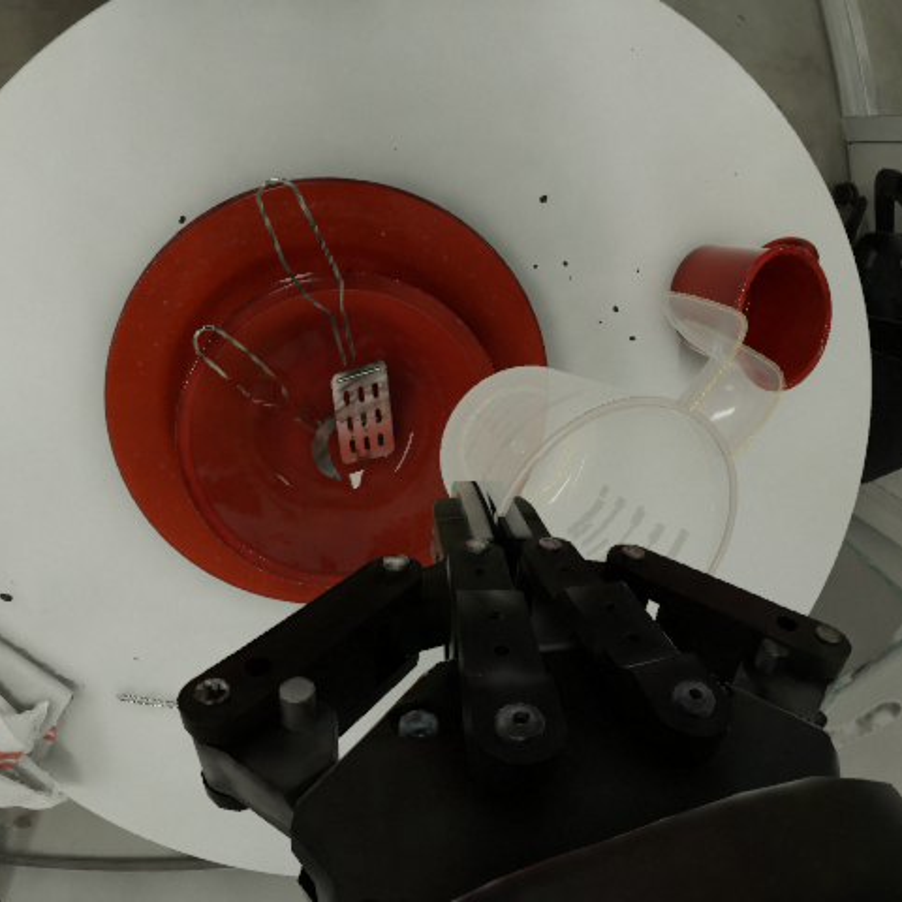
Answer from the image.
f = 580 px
Is the pointing axis of your fingers within 5 cm of the silver slotted turner at <376, 376>? Yes or no?
Answer:
Yes
Estimate how far the small steel skimmer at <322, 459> sits to the left or right of the gripper tips. A rough figure will do.
Answer:
Left 6 cm
How much approach distance remains between the fingertips and the small steel skimmer? A rough figure will do.
Answer:
Roughly 17 cm
how far do I still have to push forward to be even with the silver slotted turner at <376, 376>
A rough figure will do.
Answer:
Roughly 14 cm
